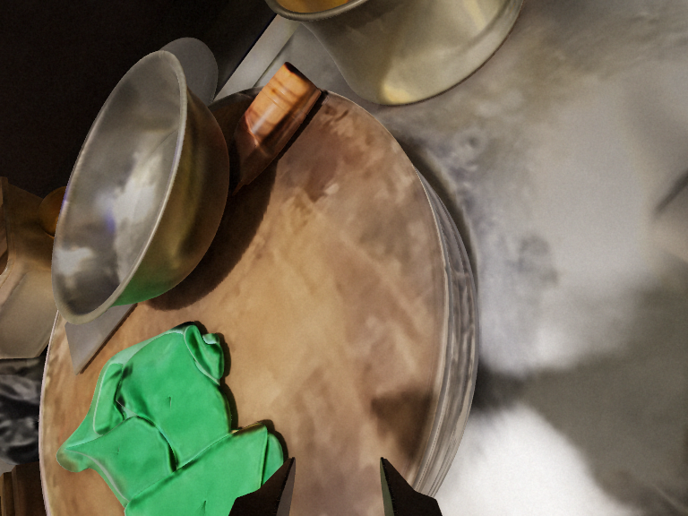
Q: Distance of the spot at pixel column 82, row 426 from the lens?
A: 33 centimetres.
Q: Let me know the depth of the cleaver at pixel column 279, row 124.
A: 28 centimetres.
Q: Could you work out the distance between the metal bowl at pixel column 120, row 227 and the cleaver at pixel column 279, row 124?
A: 18 centimetres.
Q: I'm trying to figure out if the metal bowl at pixel column 120, row 227 or the spot at pixel column 249, row 497 is closer to the camera. Which?
A: The spot at pixel column 249, row 497.
